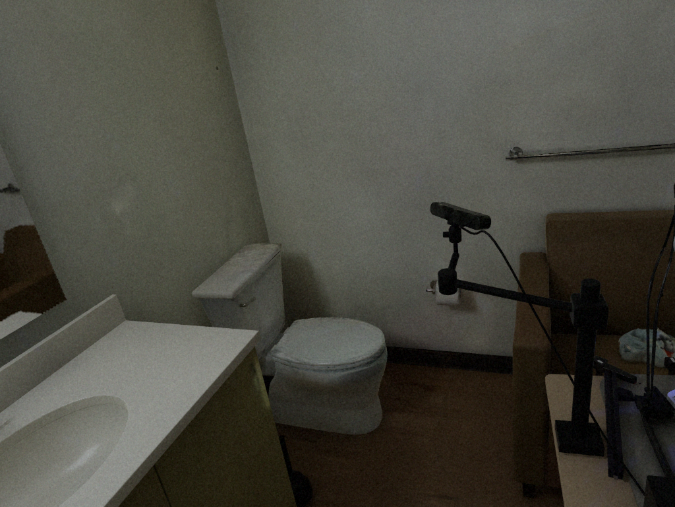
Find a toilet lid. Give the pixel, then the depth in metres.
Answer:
[318, 342], 2.089 metres

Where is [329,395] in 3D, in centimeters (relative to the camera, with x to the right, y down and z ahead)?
(-3.6, 61.9, 207.4)

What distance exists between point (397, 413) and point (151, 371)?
1291mm

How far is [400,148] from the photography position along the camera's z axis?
6.872 feet

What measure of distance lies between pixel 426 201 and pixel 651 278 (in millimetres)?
1223

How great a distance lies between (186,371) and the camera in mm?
1288

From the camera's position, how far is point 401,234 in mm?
2266

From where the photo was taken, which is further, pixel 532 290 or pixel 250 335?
pixel 532 290

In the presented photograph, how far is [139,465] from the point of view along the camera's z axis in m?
0.995

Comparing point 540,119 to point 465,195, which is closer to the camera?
point 540,119

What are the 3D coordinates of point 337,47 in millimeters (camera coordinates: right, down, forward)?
(-1, -871, 2009)

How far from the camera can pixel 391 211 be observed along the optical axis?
2235 mm

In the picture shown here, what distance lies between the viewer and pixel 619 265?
179.0 cm

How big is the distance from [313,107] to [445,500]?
5.617ft

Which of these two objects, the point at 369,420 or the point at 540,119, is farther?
the point at 369,420

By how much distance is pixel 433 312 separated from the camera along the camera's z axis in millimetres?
2384

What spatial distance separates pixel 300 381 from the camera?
205.2 cm

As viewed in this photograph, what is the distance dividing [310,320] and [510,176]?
111.1 centimetres
